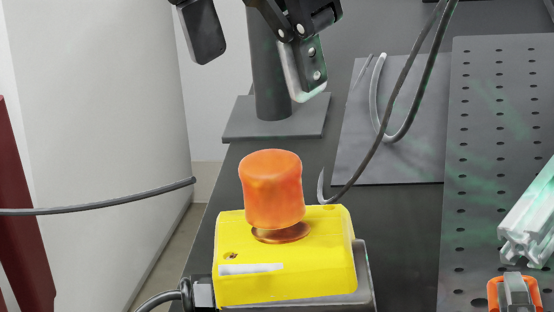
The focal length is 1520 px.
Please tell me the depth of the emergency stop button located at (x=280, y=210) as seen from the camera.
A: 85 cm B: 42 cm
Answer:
A
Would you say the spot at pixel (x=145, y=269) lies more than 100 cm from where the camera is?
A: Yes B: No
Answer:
A
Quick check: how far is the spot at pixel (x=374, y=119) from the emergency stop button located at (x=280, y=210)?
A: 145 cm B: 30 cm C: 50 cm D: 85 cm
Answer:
B
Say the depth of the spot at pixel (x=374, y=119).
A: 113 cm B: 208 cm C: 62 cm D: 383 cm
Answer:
A
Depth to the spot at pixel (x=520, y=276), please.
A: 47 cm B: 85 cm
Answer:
B
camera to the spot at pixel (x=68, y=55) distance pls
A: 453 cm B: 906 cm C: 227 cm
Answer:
C
